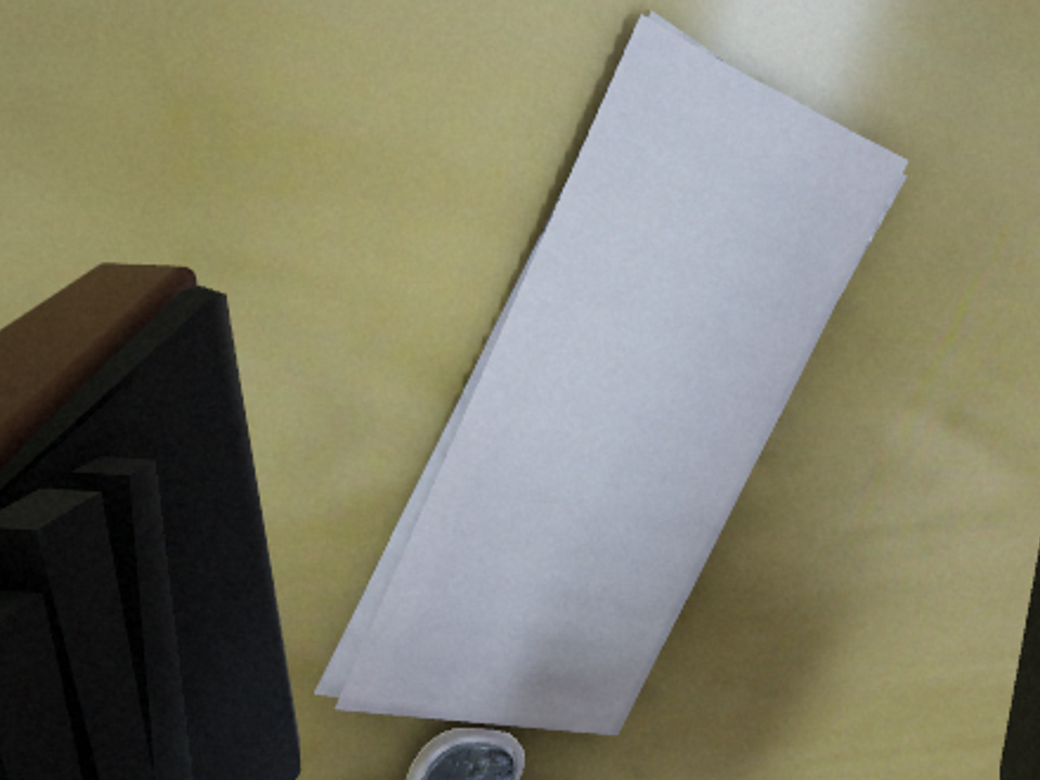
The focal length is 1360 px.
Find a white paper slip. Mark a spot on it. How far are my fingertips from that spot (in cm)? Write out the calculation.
Where the fingertips would meet: pixel (658, 554), depth ≈ 6.6 cm
White paper slip: pixel (622, 516), depth ≈ 27.2 cm
Forward = object depth - fingertip depth = 27.2 - 6.6 = 20.6 cm
Right of the fingertips ≈ -1.3 cm
Down from the fingertips ≈ 0.1 cm
Distance = sqrt(forward^2 + right^2 + down^2) = sqrt(20.6^2 + (-1.3)^2 + 0.1^2) = 20.6 cm
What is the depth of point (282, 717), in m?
0.068
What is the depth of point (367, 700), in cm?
25.9
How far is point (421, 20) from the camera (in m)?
0.208
